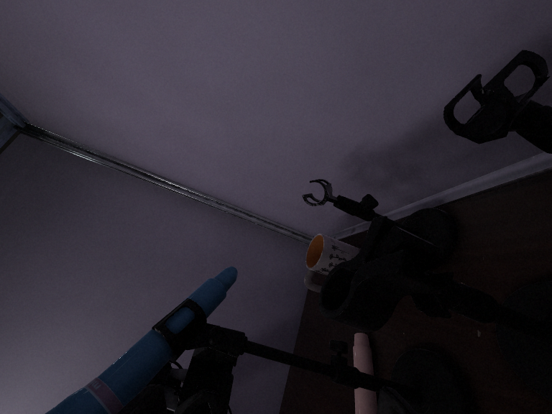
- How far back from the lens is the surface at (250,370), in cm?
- Somewhere near 71.0 cm.
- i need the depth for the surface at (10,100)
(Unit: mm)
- Close to 618 mm.
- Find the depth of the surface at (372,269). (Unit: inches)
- That's 6.5 in.
